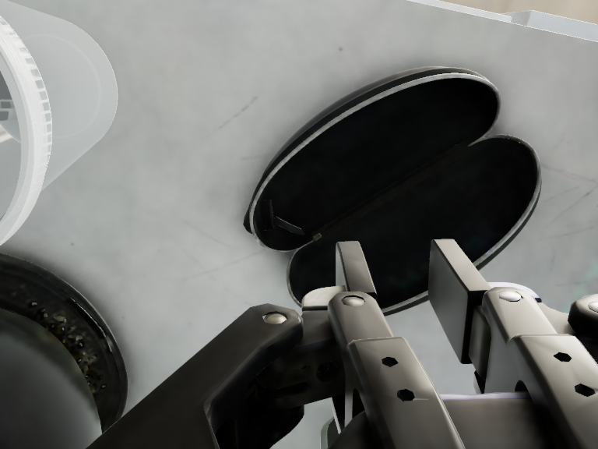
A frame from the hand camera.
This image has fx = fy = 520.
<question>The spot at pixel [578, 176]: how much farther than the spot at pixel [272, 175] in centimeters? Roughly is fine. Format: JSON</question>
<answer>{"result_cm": 5}</answer>
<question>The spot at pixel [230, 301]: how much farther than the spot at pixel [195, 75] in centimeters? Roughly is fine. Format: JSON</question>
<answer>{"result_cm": 5}</answer>
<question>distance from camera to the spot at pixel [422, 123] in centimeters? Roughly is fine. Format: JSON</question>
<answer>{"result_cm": 32}</answer>
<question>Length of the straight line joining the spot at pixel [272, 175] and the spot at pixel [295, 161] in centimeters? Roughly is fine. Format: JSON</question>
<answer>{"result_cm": 4}</answer>
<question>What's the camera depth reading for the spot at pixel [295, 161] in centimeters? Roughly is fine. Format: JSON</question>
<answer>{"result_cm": 32}</answer>
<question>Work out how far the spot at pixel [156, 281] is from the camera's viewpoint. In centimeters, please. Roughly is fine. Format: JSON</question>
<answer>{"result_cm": 36}</answer>
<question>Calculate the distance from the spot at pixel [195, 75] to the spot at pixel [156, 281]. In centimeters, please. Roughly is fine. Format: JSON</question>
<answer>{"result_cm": 14}</answer>
